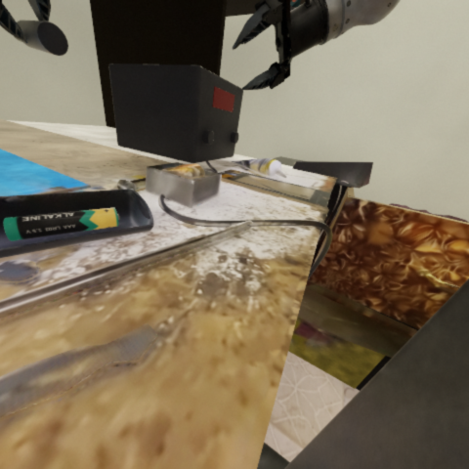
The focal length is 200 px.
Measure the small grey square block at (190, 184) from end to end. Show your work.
Actual size ~ 6.3 cm
Opposite edges: (145, 180), (219, 188)
Size in pixels = sqrt((219 - 145)**2 + (188 - 180)**2) = 74 px
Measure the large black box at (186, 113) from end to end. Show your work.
Actual size ~ 24.3 cm
Opposite edges: (114, 112), (240, 114)
Size in pixels = sqrt((240 - 114)**2 + (114 - 112)**2) = 126 px
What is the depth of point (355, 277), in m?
0.52
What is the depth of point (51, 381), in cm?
4.7
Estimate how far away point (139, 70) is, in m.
0.32
